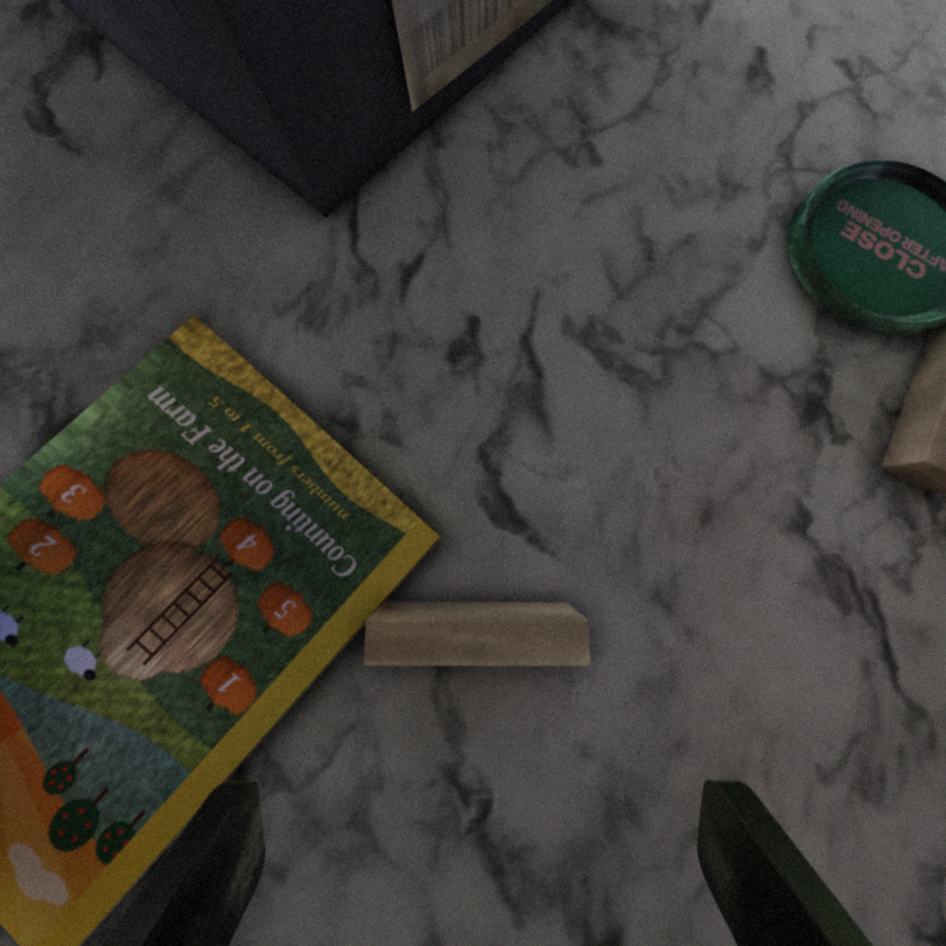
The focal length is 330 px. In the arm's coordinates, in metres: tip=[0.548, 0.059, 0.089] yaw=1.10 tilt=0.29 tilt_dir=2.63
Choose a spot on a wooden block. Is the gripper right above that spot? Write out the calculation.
Wooden block: at (475, 627)
Going straight down, the gripper lands at: (476, 656)
Gap right in the image ≈ -0.001 m
Gap up in the image ≈ 0.019 m
Image right, in the arm's axes = (cos(yaw), sin(yaw)) = (cos(1.10), sin(1.10)) = (0.454, 0.891)
Image up, in the arm's axes = (-sin(yaw), cos(yaw)) = (-0.891, 0.454)
Move = gap right · image right + gap up · image up = -0.001 · (0.454, 0.891) + 0.019 · (-0.891, 0.454) = (-0.017, 0.008) m
New position = tip + move = (0.548, 0.059) + (-0.017, 0.008) = (0.531, 0.067) m
Length of the move = √((-0.017)² + 0.008²) = 0.019 m
Lined up (within 0.02 m)? 0.019 < 0.02, so yes
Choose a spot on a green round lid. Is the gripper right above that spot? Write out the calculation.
Green round lid: at (834, 249)
Going straight down, the gripper lands at: (476, 656)
Gap right in the image ≈ 0.169 m
Gap up in the image ≈ 0.180 m
Image right, in the arm's axes = (cos(yaw), sin(yaw)) = (cos(1.10), sin(1.10)) = (0.454, 0.891)
Image up, in the arm's axes = (-sin(yaw), cos(yaw)) = (-0.891, 0.454)
Move = gap right · image right + gap up · image up = 0.169 · (0.454, 0.891) + 0.180 · (-0.891, 0.454) = (-0.084, 0.232) m
New position = tip + move = (0.548, 0.059) + (-0.084, 0.232) = (0.464, 0.291) m
Length of the move = √((-0.084)² + 0.232²) = 0.247 m
Lined up (within 0.02 m)? 0.247 ≥ 0.02, so no
